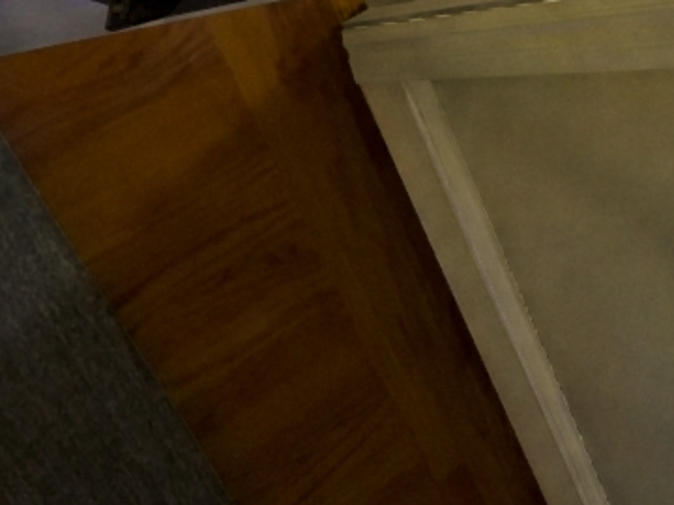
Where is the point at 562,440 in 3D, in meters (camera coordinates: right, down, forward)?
(0.289, 0.241, 1.382)

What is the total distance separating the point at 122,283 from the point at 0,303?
5.09 inches

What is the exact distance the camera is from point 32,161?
3.772ft

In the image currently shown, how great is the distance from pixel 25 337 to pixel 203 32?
1.244 feet

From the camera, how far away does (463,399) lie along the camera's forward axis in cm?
144.1

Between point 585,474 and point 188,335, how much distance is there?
0.544 meters

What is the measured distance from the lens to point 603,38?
3.017 ft

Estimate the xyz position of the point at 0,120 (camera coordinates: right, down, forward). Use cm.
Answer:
(-33.7, -13.2, 113.1)

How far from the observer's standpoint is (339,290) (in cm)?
133.6

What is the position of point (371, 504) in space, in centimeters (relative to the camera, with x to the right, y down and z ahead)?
(4.4, 32.2, 139.0)

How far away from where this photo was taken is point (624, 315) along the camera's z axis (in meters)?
1.134

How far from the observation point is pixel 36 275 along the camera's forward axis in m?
1.157

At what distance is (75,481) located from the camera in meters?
1.198

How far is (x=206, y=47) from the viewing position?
122.5 cm

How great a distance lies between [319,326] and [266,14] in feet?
1.211

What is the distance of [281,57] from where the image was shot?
4.162ft
